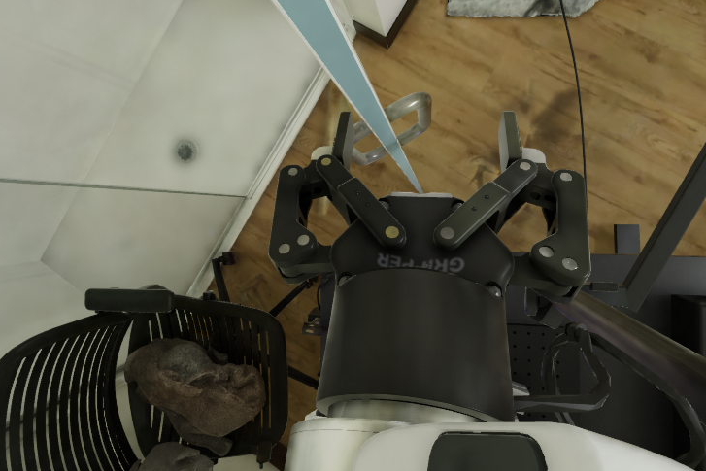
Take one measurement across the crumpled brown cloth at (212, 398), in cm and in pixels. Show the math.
Real size ~ 30.8 cm
Opposite edges: (148, 396), (264, 401)
Size in the image = sqrt((264 - 148)**2 + (401 - 396)**2) = 116 px
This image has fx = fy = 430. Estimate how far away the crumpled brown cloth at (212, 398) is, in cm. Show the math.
Distance = focal length * real size / size in the image = 430 * 30.8 / 116 = 114.2 cm
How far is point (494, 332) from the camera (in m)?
0.157
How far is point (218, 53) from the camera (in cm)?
179.2
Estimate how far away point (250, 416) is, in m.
1.136
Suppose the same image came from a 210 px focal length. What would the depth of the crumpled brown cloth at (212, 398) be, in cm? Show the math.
Distance = focal length * real size / size in the image = 210 * 30.8 / 116 = 55.8 cm
